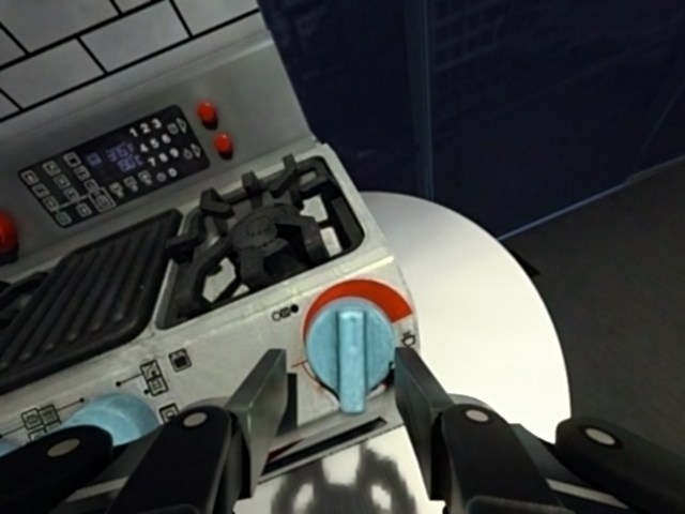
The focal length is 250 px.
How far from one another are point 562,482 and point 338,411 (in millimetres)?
95

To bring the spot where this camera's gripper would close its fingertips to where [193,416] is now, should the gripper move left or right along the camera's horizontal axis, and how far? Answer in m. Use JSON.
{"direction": "left", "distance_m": 0.027}

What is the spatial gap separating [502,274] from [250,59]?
1.710 ft

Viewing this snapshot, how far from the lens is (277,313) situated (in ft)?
0.38

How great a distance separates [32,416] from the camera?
11.8cm

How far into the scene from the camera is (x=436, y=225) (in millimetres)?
623

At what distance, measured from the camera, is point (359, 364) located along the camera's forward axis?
0.09 m

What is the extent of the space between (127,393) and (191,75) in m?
0.24

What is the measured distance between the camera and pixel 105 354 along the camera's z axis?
0.13 meters

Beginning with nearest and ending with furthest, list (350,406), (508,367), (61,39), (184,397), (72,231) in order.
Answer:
(350,406)
(184,397)
(61,39)
(72,231)
(508,367)

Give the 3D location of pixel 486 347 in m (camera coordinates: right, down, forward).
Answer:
(0.239, 0.150, 0.413)

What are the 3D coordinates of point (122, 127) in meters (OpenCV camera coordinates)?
(-0.193, -0.113, 0.218)

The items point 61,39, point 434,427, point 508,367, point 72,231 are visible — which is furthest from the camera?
point 508,367

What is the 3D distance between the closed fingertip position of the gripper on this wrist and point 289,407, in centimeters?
4.3

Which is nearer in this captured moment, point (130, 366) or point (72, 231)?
point (130, 366)

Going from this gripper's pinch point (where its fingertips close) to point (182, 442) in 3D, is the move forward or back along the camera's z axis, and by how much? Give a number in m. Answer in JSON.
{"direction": "back", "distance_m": 0.052}

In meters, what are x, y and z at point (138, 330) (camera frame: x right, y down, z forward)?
(-0.105, 0.038, 0.129)

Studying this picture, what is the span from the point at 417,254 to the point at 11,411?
0.57 m

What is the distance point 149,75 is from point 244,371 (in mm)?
271

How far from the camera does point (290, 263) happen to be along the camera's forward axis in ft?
0.54

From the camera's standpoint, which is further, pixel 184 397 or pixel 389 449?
pixel 389 449

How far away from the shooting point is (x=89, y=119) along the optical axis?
0.21 m

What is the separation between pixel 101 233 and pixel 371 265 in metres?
0.26

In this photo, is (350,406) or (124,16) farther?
(124,16)

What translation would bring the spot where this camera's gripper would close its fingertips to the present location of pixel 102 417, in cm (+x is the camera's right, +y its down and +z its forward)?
(-10.3, 2.6, 1.4)

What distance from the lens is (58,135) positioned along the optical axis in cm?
21.4

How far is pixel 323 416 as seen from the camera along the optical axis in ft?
0.39
